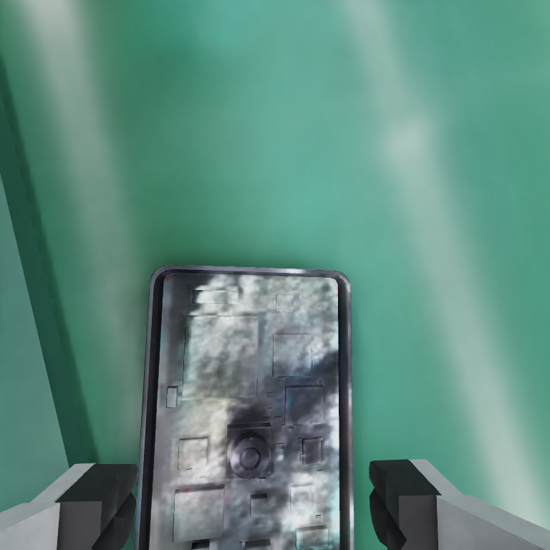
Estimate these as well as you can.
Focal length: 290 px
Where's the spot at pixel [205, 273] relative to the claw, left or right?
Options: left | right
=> left
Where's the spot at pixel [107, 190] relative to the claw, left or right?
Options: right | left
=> left
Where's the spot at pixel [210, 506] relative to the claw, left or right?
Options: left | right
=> left
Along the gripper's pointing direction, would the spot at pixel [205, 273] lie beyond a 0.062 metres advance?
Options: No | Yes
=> No
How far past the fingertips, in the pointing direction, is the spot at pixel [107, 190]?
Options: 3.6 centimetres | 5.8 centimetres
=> 3.6 centimetres
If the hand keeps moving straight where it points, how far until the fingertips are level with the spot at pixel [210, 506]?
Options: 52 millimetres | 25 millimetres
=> 25 millimetres
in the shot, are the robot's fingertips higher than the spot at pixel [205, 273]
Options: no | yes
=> no
